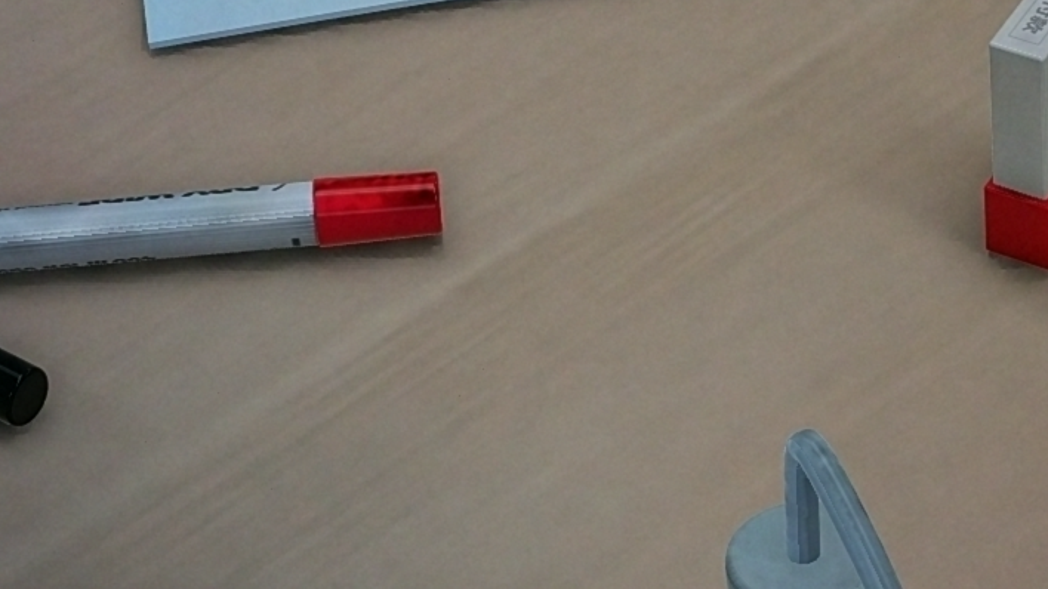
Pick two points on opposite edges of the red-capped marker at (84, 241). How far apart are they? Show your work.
Real size ≈ 1.6 cm
Edges: (81, 201), (86, 264)
Size in the image = √((86 - 81)² + (264 - 201)²) = 63 px
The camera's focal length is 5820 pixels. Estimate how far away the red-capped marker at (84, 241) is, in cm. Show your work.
Distance = focal length × real size / size in the image = 5820 × 1.6 / 63 = 147.8 cm
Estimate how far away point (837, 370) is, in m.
1.401
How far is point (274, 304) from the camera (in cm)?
143.4
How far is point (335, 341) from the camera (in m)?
1.422
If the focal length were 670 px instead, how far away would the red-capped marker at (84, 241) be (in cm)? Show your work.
Distance = focal length × real size / size in the image = 670 × 1.6 / 63 = 17.0 cm
